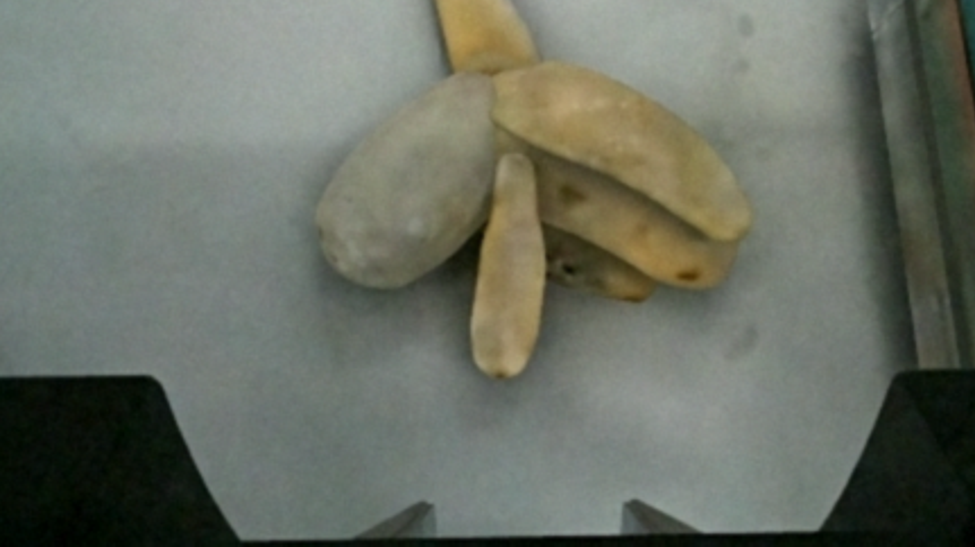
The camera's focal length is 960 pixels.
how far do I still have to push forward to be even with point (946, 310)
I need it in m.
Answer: 0.088 meters
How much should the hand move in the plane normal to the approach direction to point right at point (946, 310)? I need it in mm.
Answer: right 109 millimeters / down 28 millimeters
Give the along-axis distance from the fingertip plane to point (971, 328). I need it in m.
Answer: 0.074 meters
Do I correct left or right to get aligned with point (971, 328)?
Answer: right
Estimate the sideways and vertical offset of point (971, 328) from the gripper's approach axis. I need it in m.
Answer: right 0.108 meters / down 0.022 meters
